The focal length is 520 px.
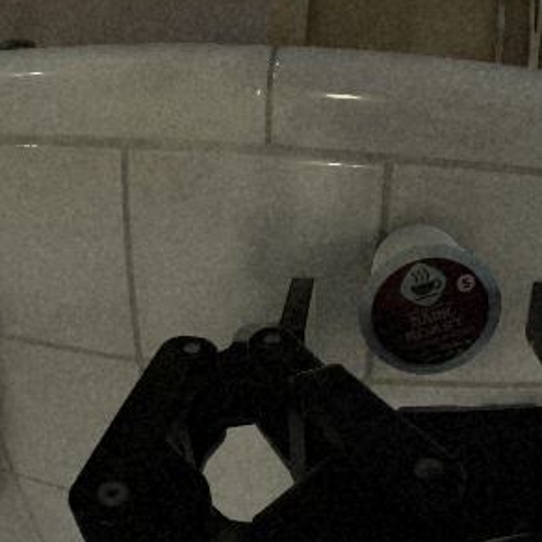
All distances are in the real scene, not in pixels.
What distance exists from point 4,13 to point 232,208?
1.273 meters

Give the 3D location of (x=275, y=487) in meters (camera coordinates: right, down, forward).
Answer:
(-0.001, 0.120, 0.273)

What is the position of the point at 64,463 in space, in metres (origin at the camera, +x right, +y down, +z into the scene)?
(-0.131, 0.119, 0.295)

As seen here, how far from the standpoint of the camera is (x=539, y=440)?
0.085m

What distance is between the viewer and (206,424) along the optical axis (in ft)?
0.404

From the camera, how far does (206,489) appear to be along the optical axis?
80 millimetres

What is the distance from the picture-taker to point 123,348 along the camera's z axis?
0.828 feet

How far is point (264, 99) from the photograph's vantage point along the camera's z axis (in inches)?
7.73

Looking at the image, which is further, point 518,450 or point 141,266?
point 141,266

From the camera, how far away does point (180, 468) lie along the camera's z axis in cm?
8.3

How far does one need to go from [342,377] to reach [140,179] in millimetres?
150

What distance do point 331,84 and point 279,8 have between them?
109 millimetres

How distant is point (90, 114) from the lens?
0.210 m

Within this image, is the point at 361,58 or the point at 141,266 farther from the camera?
the point at 141,266

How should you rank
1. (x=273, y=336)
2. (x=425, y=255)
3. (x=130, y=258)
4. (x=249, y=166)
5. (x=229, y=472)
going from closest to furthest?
(x=273, y=336)
(x=425, y=255)
(x=249, y=166)
(x=130, y=258)
(x=229, y=472)

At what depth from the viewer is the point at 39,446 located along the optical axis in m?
0.293
